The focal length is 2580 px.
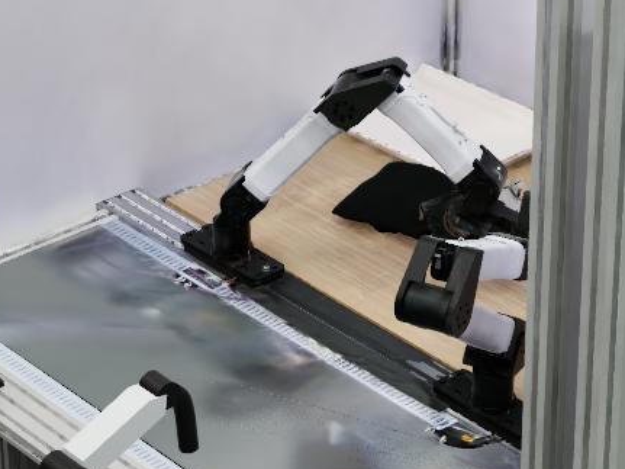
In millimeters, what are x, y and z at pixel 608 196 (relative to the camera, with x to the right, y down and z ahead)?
(349, -45, 3051)

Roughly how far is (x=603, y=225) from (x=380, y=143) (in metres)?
1.56

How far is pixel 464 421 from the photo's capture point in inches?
152.11

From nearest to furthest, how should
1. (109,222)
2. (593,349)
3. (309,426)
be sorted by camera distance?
(593,349) → (309,426) → (109,222)

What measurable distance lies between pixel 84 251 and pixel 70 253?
0.02 meters

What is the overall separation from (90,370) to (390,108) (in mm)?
622

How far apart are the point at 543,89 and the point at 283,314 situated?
1.09 meters

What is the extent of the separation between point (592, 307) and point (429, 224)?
109.1 cm

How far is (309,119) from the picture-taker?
4.09 metres

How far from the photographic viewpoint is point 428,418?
387.1 centimetres

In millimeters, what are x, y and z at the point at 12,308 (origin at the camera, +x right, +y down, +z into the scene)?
(-484, 119, 4169)

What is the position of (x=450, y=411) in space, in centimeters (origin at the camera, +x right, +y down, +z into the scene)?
(20.7, 26.6, 388.8)

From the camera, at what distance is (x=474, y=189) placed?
407.3cm

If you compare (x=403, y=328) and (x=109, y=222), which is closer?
(x=403, y=328)

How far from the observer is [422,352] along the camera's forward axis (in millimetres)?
4037

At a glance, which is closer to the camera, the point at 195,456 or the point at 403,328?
the point at 195,456

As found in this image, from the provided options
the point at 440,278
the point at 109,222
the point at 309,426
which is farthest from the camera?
the point at 109,222

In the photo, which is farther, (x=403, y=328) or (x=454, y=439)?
(x=403, y=328)

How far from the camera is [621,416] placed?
3.30 m

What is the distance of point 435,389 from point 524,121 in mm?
949

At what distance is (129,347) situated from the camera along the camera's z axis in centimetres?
405.9

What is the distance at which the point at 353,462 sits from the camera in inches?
148.56

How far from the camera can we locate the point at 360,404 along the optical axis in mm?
3908
